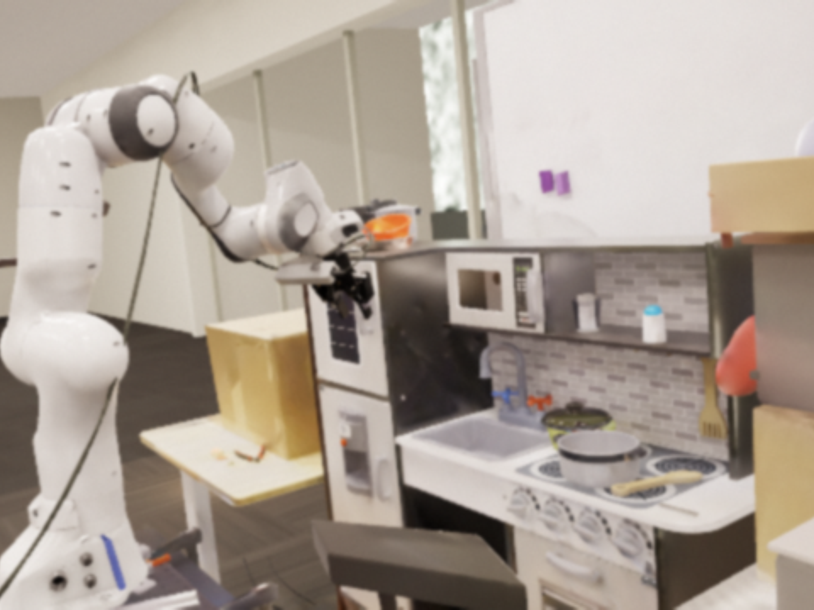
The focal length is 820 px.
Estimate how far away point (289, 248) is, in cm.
143.4
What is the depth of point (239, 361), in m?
2.285
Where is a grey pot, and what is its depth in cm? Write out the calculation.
Location: (614, 454)
Opposite edges: (560, 459), (641, 459)
Size in pixels = 641 − 560 = 81 px
Physical size ≈ 12.1 cm
Depth = focal length × physical size ÷ size in pixels = 820 × 12.1 ÷ 81 = 122.5 cm
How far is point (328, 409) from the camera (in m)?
1.887
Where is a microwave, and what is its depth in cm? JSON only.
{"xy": [492, 280], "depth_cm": 160.2}
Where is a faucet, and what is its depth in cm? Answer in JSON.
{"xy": [497, 344], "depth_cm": 164.0}
